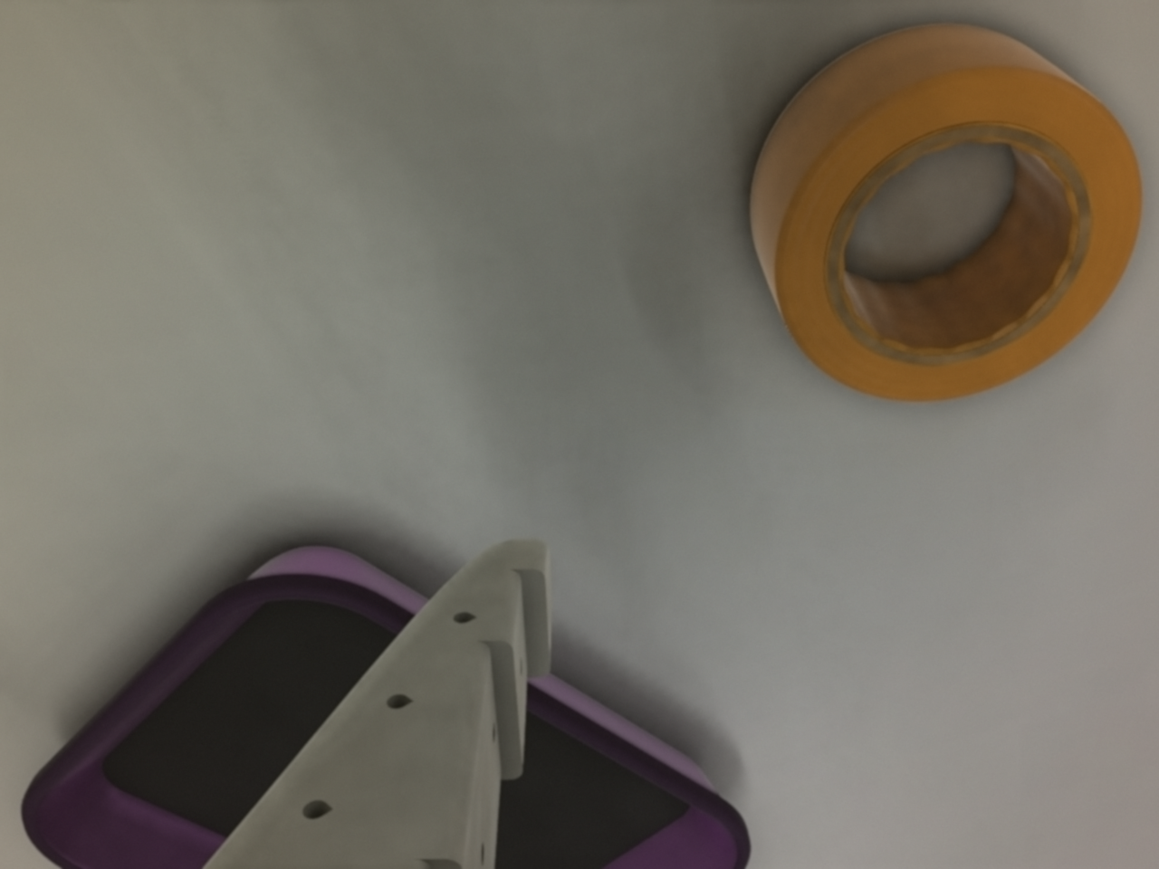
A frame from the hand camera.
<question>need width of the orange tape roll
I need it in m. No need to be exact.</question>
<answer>0.04 m.</answer>
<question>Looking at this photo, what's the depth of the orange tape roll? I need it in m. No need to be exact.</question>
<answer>0.13 m.</answer>
